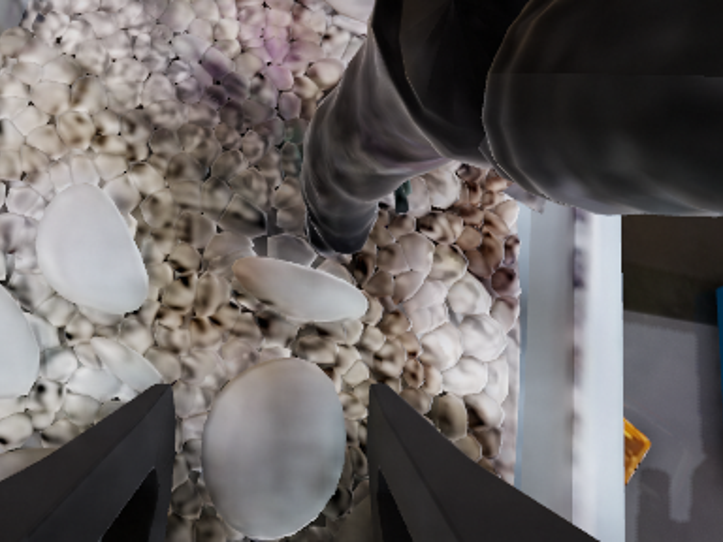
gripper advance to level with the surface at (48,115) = 4.1 centimeters
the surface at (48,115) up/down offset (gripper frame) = Up by 4.4 centimeters
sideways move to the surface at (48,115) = Left by 4.8 centimeters
